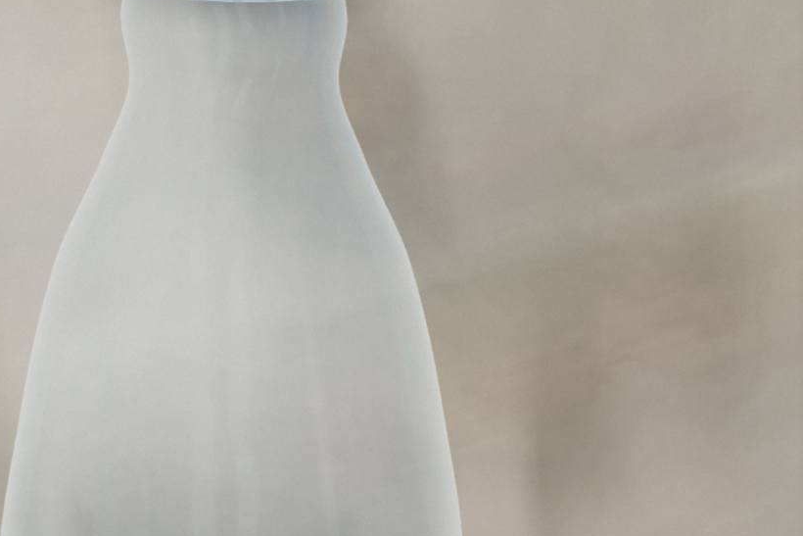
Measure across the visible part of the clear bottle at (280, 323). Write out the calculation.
True size ≈ 4.8 cm
Endpoints: (38, 323), (425, 323)
Size in the image = 425 - 38 = 387 px
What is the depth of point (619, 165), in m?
0.163
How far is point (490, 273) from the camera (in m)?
0.166
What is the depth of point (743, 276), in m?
0.167
